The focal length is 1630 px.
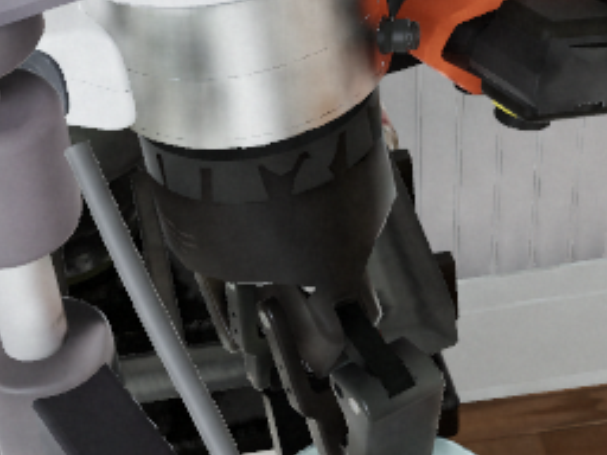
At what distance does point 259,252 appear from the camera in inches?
19.12

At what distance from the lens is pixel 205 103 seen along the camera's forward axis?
1.464 ft

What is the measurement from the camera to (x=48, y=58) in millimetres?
465

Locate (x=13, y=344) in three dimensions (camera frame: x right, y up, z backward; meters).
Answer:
(-0.059, -0.024, -0.326)

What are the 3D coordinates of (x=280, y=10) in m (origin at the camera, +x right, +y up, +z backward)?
(-0.006, 0.058, -0.432)

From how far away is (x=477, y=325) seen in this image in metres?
1.94

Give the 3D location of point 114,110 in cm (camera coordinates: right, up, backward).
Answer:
(-5.4, 3.4, -46.3)

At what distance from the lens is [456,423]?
78.3cm

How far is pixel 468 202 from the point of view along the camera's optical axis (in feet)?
6.00

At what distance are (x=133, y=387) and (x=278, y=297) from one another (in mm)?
230

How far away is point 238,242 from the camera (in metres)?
0.48

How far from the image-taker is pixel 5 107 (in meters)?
0.29

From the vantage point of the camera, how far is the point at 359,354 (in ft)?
1.63
